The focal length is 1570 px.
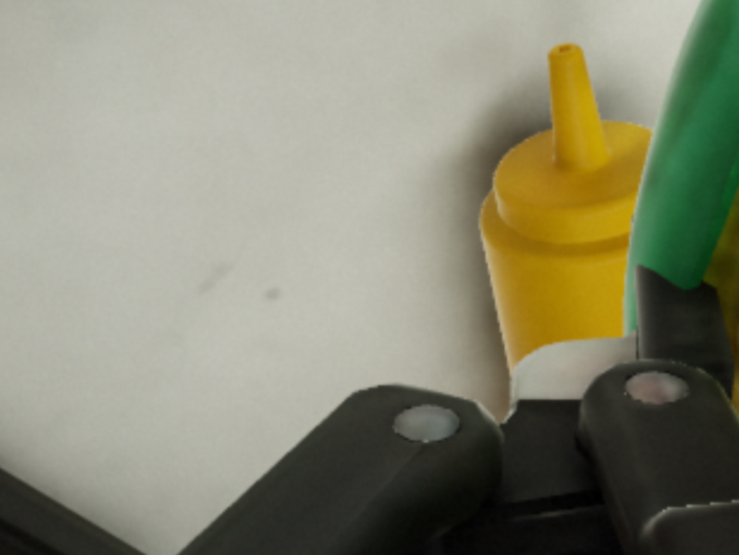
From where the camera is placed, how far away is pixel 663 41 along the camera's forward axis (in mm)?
256

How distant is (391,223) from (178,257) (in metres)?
0.035

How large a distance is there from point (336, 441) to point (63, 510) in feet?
0.543

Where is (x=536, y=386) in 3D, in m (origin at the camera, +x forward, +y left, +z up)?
(0.137, -0.015, -0.010)

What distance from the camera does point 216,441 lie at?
27.8 centimetres

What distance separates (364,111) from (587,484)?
0.138 m

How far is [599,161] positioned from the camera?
0.785ft

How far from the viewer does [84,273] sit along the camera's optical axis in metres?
0.257

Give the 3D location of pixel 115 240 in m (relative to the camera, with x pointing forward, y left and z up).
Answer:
(0.255, 0.041, 0.006)

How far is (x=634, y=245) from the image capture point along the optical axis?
6.06 inches

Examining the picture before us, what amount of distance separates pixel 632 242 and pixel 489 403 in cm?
13.3

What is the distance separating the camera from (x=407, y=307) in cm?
27.2

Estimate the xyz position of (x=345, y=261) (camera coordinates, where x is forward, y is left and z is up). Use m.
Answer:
(0.265, 0.004, 0.003)

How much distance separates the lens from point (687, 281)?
0.145m

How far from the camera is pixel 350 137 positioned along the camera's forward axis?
0.254m

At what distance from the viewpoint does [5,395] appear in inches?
10.46

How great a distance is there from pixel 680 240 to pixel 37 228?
0.439ft
